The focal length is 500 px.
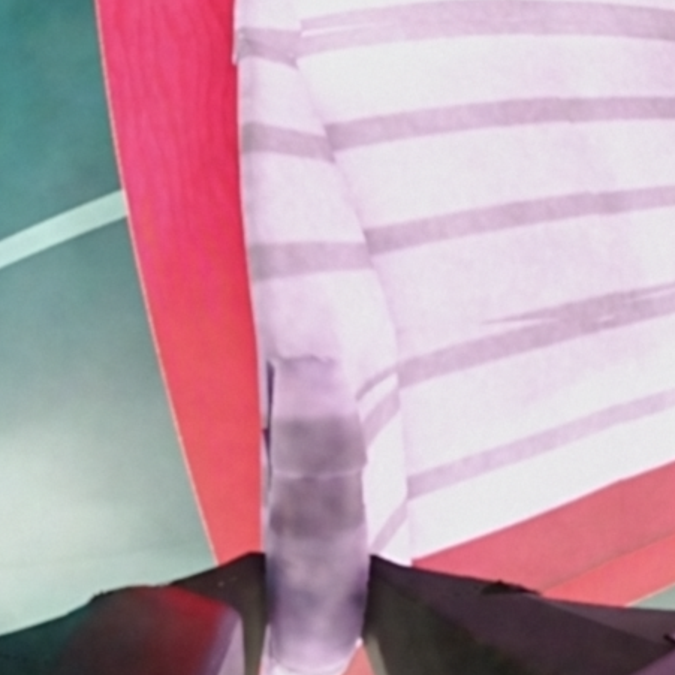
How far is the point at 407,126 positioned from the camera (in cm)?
10.9

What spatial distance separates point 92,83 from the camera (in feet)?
0.619

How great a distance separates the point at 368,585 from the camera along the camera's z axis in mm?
60

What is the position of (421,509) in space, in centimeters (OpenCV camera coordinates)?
(2.0, 3.9, 10.9)

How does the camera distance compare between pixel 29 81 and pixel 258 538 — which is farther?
pixel 29 81

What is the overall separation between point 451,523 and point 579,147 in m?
0.100

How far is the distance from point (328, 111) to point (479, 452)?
86 millimetres

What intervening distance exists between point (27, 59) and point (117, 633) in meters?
0.264

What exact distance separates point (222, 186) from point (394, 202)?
0.042 m

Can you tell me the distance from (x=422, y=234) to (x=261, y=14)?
66 mm

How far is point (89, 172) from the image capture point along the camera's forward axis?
192mm

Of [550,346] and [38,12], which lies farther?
[38,12]

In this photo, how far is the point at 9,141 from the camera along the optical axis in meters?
0.189

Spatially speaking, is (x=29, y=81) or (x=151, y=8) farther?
(x=29, y=81)

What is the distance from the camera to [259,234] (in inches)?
3.35

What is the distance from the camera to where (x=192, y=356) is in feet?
0.386

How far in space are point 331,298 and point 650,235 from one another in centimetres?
9.3

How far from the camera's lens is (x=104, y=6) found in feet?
0.359

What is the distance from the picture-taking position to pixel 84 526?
20.3 centimetres

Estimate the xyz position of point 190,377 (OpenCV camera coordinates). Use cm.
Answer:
(-3.6, 1.0, 11.8)

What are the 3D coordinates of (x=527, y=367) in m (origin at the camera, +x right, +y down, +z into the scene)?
(0.045, 0.007, 0.113)
